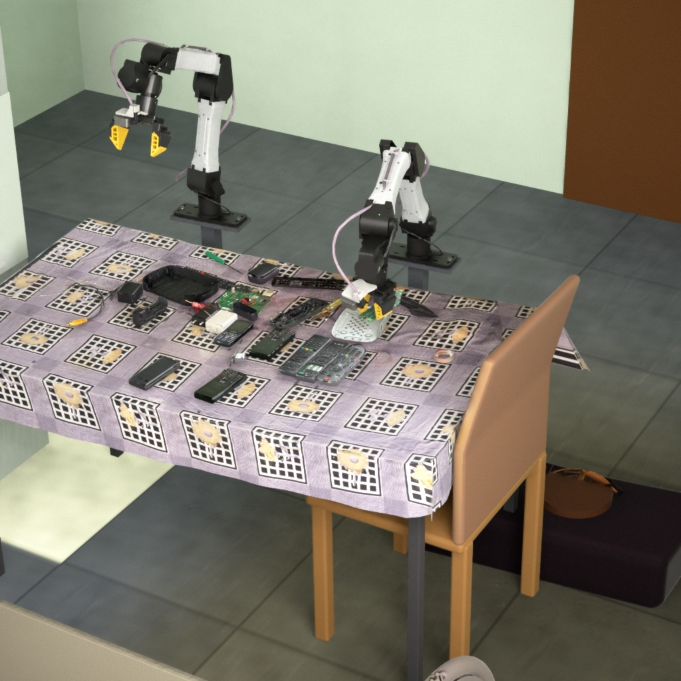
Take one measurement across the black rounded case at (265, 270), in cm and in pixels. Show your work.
Physical size ~ 8.5 cm
Edge pixels: (249, 281), (276, 265)
Size in pixels = sqrt((276 - 249)**2 + (281 - 265)**2) = 31 px
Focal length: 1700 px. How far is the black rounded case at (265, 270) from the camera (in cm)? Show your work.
Depth = focal length * physical size / size in pixels = 1700 * 8.5 / 31 = 466.1 cm
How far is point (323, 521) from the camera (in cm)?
406.5
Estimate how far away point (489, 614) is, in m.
4.34
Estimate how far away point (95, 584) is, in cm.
446.8
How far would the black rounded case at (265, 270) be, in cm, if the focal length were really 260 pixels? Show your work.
Depth = focal length * physical size / size in pixels = 260 * 8.5 / 31 = 71.3 cm
